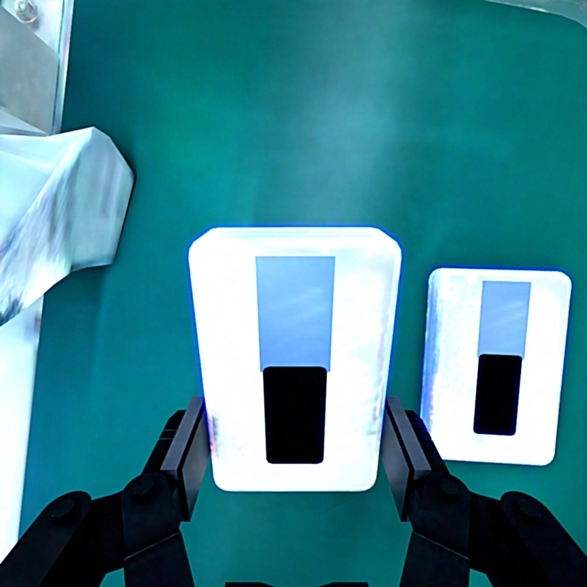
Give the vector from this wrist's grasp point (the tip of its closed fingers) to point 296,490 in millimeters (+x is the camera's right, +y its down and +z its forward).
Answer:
(0, 32, 2)

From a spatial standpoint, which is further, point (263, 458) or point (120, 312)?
point (120, 312)

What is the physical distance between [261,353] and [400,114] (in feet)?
0.526

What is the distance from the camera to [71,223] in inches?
6.63

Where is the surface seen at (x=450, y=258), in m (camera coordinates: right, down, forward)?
(0.091, -0.021, 0.195)

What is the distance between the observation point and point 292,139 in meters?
0.195

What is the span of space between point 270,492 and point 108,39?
0.294 metres

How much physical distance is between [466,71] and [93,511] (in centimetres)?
25.4

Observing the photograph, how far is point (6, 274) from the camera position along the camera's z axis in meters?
0.137

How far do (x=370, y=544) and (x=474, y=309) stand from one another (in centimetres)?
16.3

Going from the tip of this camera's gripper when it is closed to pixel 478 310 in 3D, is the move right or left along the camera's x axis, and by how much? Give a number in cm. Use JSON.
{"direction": "right", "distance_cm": 9.8}

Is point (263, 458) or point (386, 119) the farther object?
point (386, 119)

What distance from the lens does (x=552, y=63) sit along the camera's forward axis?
183 millimetres

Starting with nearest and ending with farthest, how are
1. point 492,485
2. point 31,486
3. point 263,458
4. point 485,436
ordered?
point 263,458
point 485,436
point 492,485
point 31,486

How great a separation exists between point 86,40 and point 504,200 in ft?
0.856

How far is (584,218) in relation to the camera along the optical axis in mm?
189

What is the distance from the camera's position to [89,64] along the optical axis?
0.653ft

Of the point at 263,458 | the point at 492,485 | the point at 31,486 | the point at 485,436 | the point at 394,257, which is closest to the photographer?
the point at 394,257

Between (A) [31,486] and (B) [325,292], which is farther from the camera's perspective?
(A) [31,486]

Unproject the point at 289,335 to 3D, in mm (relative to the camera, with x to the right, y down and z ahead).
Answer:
(-1, 14, 113)

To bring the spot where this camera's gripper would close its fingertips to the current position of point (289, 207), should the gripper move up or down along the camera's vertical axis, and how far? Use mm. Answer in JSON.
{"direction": "up", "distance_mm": 100}

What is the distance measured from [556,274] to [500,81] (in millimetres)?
110

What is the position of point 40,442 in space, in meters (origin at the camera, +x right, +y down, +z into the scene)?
(-0.168, 0.099, 0.223)

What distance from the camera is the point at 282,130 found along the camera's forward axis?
0.195 metres

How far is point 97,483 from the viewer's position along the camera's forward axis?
22.3 centimetres

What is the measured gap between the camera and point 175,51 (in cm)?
19.5

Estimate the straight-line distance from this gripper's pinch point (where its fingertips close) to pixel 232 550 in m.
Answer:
0.151
